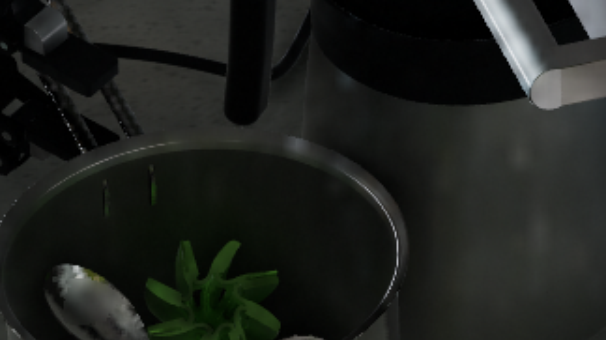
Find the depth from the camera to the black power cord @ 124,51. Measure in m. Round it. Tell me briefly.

Its depth is about 2.5 meters.

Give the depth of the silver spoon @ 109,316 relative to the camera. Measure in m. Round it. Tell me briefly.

I'd say 2.4 meters.

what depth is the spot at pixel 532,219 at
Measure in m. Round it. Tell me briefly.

Maybe 2.3 meters.

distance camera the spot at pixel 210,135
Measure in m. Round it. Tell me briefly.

Looks like 2.4 meters.

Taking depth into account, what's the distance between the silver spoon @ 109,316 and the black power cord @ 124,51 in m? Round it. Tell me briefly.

I get 0.2 meters.

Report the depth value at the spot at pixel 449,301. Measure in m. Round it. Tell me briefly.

2.4 meters from the camera.

